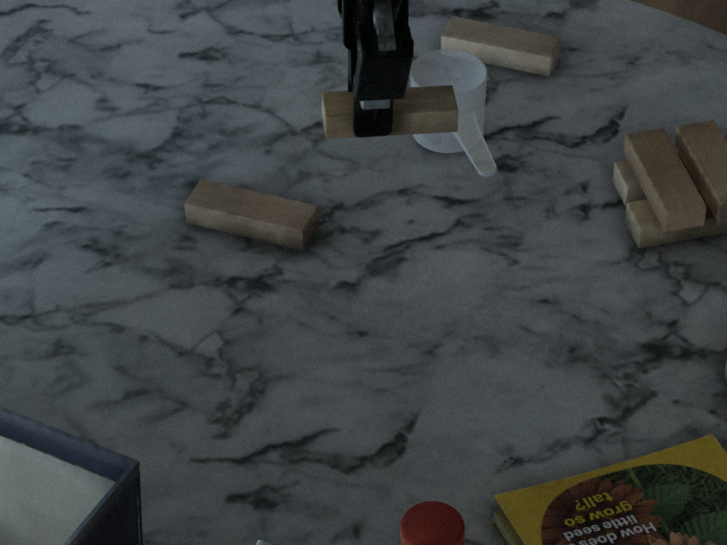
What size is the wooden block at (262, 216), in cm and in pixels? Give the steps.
Real size ≈ 7.8 cm
Edges: (187, 198), (316, 229)
Apparent size = √((316 - 187)² + (229 - 198)²) = 133 px
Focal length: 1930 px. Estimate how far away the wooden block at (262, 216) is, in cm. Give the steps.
Distance from the camera = focal length × real size / apparent size = 1930 × 7.8 / 133 = 113.2 cm
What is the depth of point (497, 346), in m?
1.066
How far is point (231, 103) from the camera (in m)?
1.229
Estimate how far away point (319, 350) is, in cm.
106.2
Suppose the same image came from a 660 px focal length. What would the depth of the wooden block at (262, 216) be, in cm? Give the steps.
Distance from the camera = focal length × real size / apparent size = 660 × 7.8 / 133 = 38.7 cm
